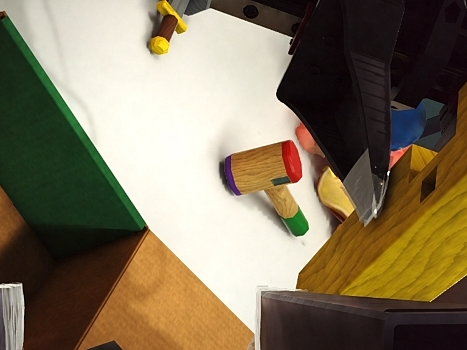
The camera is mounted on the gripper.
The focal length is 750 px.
### How far to the side of the end effector does point (356,137) lie? Use millimetres.
76 to the right

### Would the gripper have to move left or right to meet point (367,77)?
right

### fingertips to point (367,77), forward component along the approach axis only? Use millimetres. Leave out the unit.
105

### tell me up or down in the wrist image to point at point (356,137)
up

### In the end effector's frame, where vertically is point (367,77) compared with the gripper's line of pointing? Use millimetres.
40 up

### How far forward must the end effector still travel before its fingertips draw level with point (356,137)? Use millimetres. Leave out the unit.
115

